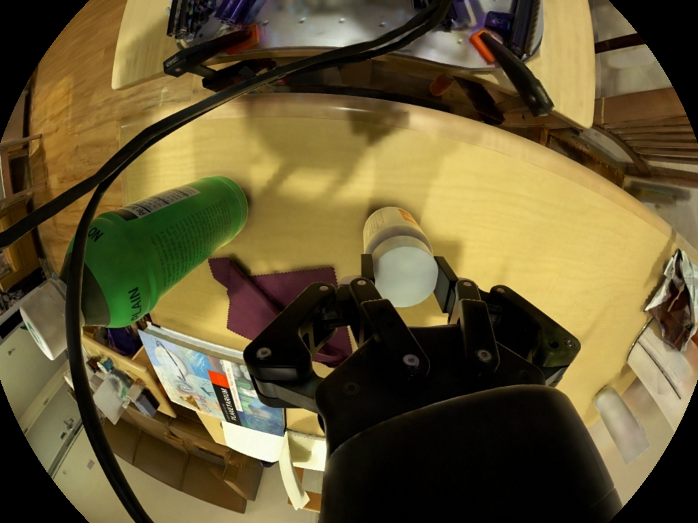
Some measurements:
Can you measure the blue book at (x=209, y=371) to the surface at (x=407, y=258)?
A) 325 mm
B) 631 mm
A) 325 mm
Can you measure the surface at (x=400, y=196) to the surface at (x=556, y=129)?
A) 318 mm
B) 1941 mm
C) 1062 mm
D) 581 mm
D) 581 mm
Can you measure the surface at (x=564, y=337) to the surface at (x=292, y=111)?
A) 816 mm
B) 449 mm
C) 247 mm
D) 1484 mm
C) 247 mm
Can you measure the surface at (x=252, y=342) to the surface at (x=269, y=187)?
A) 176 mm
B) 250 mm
A) 176 mm
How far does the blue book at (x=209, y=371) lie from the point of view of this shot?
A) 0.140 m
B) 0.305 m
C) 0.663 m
B) 0.305 m
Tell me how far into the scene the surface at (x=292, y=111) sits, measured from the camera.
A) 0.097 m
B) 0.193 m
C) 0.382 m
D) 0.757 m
B) 0.193 m
